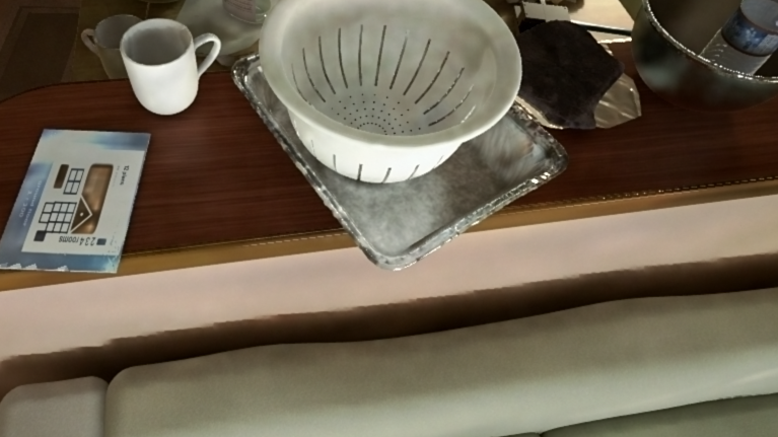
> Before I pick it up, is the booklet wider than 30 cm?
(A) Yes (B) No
B
